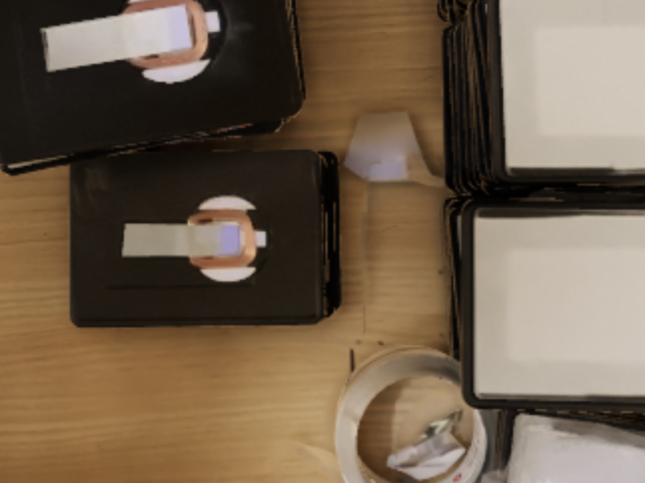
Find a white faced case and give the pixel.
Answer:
[538, 276]

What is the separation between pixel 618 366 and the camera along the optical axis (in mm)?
384

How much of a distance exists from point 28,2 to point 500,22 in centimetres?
23.2

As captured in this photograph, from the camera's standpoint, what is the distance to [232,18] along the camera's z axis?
1.098 feet

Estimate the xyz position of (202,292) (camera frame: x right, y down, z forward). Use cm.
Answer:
(-7.2, 2.8, 44.1)

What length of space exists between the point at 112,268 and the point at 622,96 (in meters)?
0.295

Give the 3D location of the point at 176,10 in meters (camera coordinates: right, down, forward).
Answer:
(-0.069, -0.109, 0.331)

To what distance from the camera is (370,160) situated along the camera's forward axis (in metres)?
0.468

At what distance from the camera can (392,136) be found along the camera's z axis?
0.465 meters

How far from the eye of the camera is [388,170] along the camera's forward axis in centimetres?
46.8

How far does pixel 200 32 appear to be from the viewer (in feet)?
1.098

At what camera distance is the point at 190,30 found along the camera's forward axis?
1.096 feet

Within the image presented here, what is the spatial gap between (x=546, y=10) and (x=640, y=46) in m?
0.050

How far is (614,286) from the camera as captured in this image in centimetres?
38.1

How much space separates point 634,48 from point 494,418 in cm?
22.4
